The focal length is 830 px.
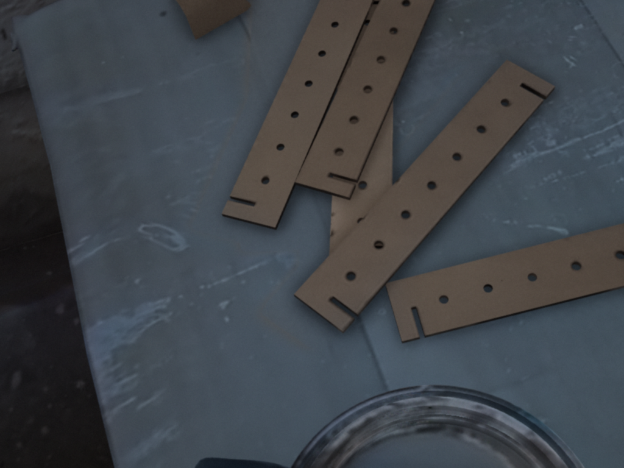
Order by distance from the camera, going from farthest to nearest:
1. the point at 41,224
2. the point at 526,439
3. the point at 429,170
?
the point at 41,224 → the point at 429,170 → the point at 526,439

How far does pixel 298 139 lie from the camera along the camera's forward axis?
0.497 meters

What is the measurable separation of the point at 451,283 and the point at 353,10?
201 mm

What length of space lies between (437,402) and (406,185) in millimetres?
206

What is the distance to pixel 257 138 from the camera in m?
0.503

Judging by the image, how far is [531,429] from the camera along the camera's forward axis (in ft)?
0.925

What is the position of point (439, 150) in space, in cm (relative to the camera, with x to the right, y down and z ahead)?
(7.4, -4.9, 48.1)

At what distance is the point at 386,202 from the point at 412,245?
0.101 ft

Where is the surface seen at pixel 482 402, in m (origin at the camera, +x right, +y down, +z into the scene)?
(0.059, 0.058, 0.288)

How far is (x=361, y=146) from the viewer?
48.8cm

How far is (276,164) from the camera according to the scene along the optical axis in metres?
0.491

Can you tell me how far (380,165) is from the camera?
1.588 feet

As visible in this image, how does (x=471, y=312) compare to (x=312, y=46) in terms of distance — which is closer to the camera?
(x=471, y=312)

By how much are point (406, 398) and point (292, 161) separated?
0.745ft

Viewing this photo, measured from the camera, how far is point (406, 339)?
1.418 ft

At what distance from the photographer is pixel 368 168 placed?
0.484 metres

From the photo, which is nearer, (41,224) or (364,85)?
(364,85)
